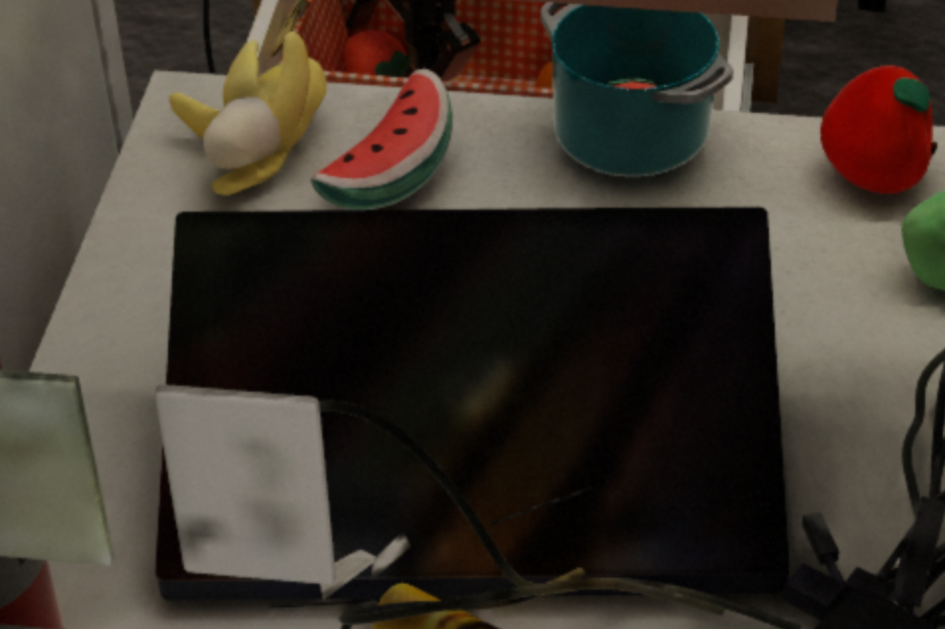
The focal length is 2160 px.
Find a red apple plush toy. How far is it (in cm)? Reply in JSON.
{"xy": [888, 155], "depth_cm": 142.6}
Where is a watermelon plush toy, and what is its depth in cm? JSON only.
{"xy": [392, 149], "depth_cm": 143.5}
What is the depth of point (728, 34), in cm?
180.4
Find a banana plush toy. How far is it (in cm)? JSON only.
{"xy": [261, 105], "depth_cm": 145.0}
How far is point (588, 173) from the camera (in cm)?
148.5
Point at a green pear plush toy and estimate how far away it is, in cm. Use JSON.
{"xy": [944, 242], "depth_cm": 136.6}
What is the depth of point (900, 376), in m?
1.342
